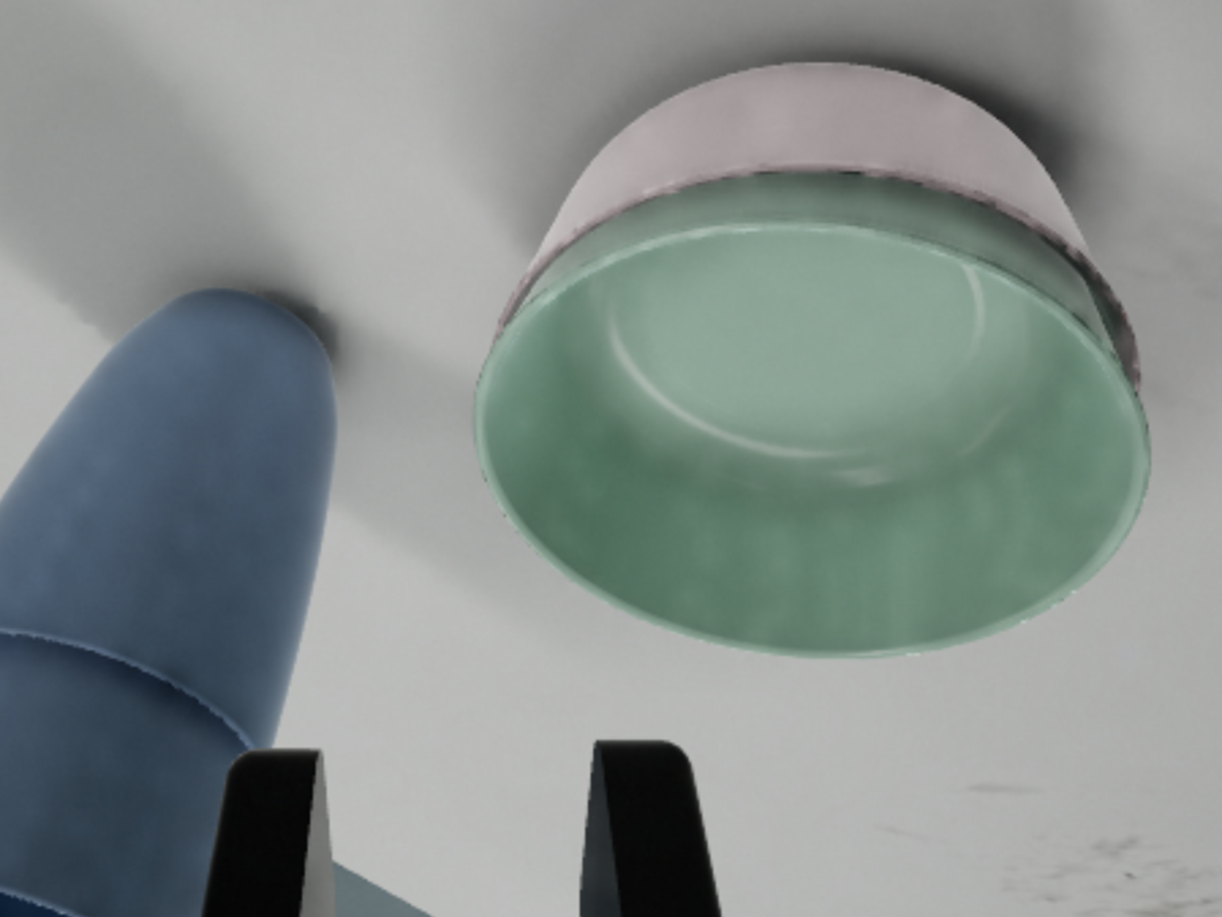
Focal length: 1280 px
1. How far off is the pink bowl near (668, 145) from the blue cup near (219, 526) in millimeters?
Around 115 mm
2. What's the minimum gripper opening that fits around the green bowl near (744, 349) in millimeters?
Around 113 mm
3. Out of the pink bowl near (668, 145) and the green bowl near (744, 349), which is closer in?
The pink bowl
